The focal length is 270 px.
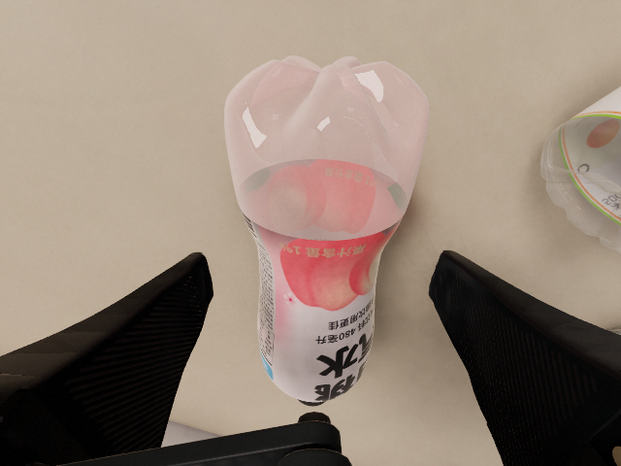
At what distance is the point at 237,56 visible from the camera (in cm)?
11.0

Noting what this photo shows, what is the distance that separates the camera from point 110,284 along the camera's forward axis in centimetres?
18.9

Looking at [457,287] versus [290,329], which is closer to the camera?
[457,287]

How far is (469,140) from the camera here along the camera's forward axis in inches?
5.13

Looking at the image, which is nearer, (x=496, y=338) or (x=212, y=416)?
(x=496, y=338)

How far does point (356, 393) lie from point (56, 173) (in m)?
0.306

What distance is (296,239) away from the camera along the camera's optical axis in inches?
3.26

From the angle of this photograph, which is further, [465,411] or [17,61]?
[465,411]

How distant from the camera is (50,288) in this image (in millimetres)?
191

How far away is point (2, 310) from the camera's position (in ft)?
0.668

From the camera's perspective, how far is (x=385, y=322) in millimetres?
215

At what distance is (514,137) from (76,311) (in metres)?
0.303

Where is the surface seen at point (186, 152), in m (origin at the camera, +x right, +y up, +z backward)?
(-0.061, 0.039, -0.134)

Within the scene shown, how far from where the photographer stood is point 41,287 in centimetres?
19.0

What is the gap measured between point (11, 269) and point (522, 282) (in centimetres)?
34.5

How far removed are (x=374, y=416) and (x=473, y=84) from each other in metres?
0.346

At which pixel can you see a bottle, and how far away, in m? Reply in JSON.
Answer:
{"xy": [303, 151], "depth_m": 0.067}

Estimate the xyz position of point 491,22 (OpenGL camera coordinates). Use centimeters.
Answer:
(6.9, 8.0, -10.4)
